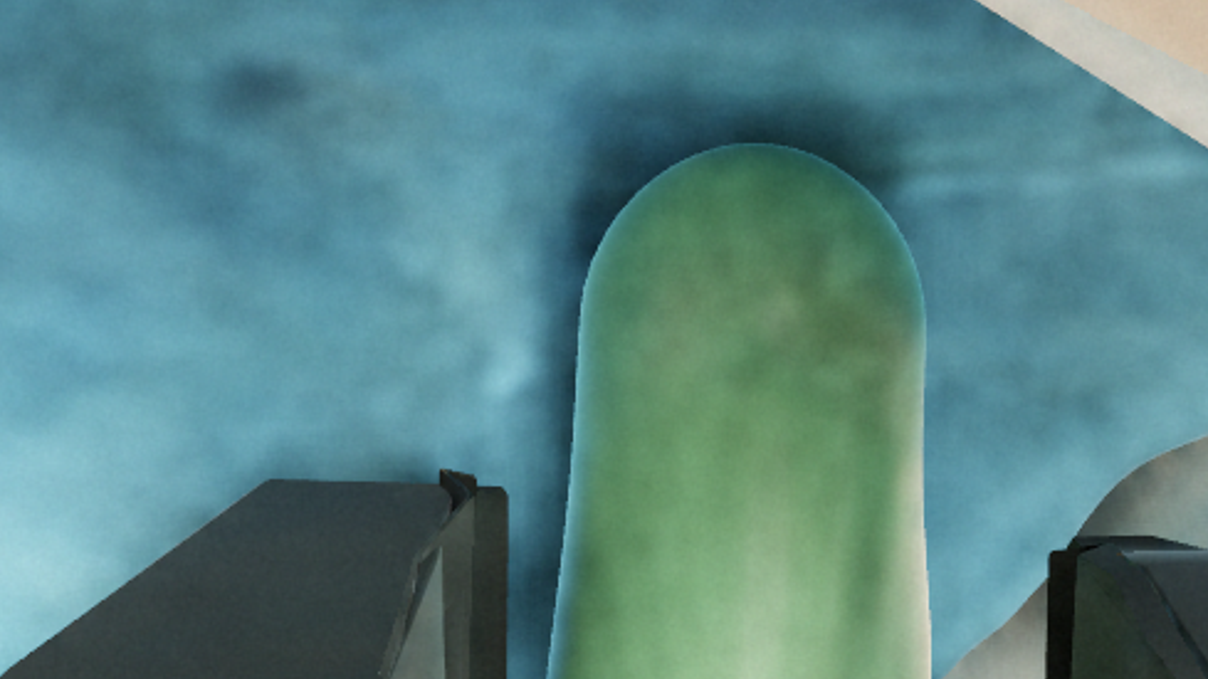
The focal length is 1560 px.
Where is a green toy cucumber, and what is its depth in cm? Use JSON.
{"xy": [757, 544], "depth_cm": 6.6}
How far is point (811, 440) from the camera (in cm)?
6.4
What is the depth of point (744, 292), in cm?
6.3
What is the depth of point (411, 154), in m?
0.07
